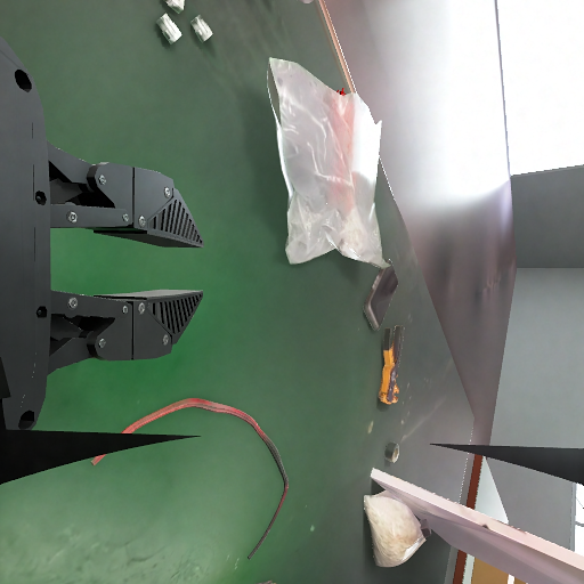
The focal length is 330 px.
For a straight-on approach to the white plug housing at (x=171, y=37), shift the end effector 52mm to the left and 217mm up.
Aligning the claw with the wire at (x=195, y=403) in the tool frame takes 44mm to the left and 137mm down.
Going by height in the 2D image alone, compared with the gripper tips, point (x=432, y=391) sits lower.
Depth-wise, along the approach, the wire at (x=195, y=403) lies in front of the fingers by 131mm.
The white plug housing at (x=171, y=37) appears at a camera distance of 305mm.
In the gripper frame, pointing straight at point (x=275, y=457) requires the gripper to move down.
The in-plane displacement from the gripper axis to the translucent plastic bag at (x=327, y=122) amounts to 94mm to the right and 178mm up.
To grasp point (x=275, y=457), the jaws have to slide right.
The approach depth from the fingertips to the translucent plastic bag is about 202mm.
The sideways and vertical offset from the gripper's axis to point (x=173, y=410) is 60mm to the left and 138mm down.
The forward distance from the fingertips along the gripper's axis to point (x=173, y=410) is 113mm.
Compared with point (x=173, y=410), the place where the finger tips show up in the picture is higher.
